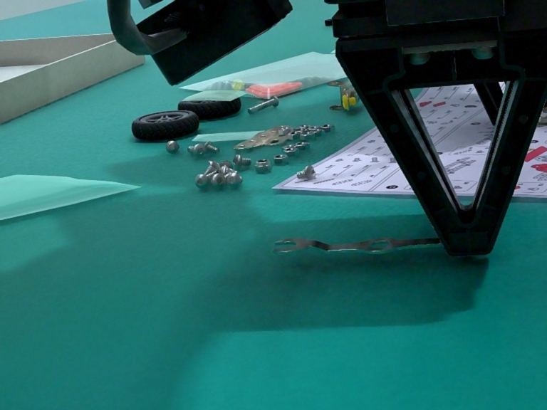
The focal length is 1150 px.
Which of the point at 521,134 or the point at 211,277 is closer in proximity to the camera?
the point at 521,134

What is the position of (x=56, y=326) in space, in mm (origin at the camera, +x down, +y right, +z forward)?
(38, -67, 357)

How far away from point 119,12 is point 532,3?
11.8cm

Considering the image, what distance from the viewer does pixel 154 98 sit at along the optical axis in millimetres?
734

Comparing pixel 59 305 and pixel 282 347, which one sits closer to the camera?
pixel 282 347

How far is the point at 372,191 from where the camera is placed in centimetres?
46.1

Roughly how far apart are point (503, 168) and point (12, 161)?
31.6 cm

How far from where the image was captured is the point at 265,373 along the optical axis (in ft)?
1.00

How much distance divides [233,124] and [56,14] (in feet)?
2.60

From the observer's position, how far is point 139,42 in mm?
284

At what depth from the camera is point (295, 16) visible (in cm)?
108.3

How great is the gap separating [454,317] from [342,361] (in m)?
0.04

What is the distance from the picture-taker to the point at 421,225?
0.42m

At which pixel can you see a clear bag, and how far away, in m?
[15,194], 0.502 m

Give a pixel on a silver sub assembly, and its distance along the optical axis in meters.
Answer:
[346, 92], 0.618 meters

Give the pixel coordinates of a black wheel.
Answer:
[147, 124]

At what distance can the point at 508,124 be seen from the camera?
1.136 ft

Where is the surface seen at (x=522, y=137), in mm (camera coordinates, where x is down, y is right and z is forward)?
(-21, 77, 357)

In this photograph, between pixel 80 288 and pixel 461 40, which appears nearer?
pixel 461 40

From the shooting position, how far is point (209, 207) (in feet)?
1.54

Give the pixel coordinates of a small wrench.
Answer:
(310, 245)
